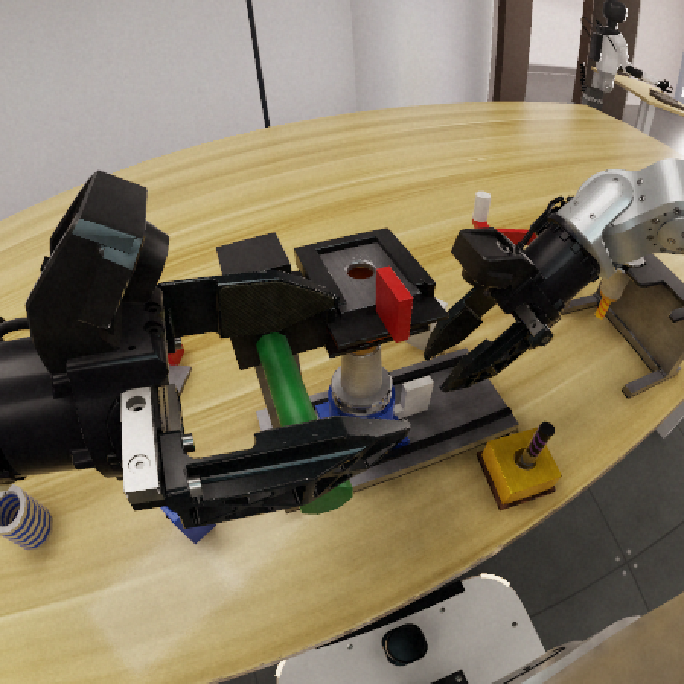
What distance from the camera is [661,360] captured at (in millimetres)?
376

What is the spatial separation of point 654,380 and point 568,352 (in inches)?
4.11

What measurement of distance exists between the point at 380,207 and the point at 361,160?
203 mm

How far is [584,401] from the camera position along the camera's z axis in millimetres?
369

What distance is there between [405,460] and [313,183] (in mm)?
539

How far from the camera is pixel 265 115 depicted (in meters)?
1.233

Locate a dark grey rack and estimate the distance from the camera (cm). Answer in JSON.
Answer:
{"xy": [657, 335], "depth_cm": 37.7}

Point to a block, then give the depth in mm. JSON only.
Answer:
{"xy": [512, 479], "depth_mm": 292}

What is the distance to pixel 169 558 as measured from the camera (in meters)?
0.279

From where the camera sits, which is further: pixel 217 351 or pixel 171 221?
pixel 171 221

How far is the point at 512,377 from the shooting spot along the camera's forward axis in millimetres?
394

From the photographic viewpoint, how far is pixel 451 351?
420 mm

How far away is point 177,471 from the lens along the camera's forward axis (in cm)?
9.9

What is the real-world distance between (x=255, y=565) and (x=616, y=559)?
43.07 inches

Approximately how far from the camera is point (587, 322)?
0.446 metres

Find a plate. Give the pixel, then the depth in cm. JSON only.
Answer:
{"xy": [361, 300], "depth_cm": 21.3}

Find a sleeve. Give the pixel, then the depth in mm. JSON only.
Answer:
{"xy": [32, 517], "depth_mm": 263}

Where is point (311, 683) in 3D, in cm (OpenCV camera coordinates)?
(-4.4, 61.6, 59.2)

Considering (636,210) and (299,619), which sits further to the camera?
(299,619)

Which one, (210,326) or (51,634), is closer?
(210,326)

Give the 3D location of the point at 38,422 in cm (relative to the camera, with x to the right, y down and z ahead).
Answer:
(-8.9, 2.3, 10.1)
